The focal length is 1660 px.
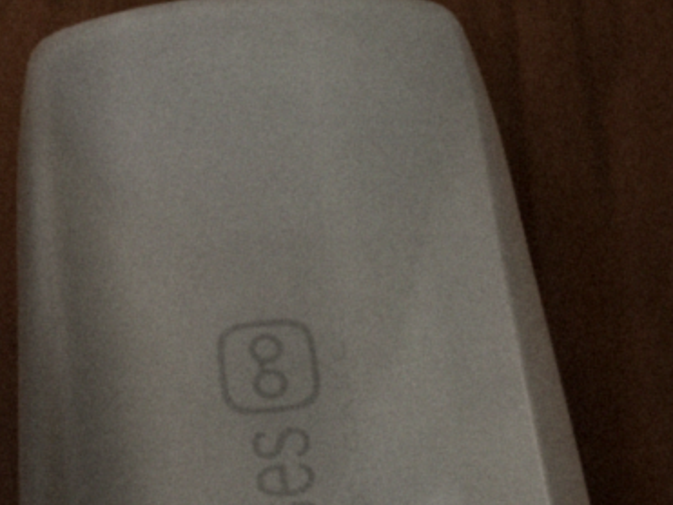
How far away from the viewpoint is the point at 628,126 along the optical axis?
0.233m

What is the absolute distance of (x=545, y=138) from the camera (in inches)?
9.38

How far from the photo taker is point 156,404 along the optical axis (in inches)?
7.20

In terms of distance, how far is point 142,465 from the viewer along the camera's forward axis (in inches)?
7.06

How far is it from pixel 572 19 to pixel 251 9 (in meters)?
0.053

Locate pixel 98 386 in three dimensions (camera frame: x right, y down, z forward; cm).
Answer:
(-2.7, 1.5, 18.5)

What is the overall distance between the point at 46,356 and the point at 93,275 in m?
0.011

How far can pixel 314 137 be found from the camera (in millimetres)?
204

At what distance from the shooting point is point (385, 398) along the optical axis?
0.603 feet

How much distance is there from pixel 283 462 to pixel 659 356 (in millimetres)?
60

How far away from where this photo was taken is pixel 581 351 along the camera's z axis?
22.1 cm

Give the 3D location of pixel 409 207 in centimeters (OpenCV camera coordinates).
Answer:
(0.9, -0.5, 19.8)

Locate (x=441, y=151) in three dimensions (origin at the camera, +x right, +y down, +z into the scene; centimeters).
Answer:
(1.3, -1.2, 20.3)

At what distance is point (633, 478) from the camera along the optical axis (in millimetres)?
210

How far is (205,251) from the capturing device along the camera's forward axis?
0.194 metres
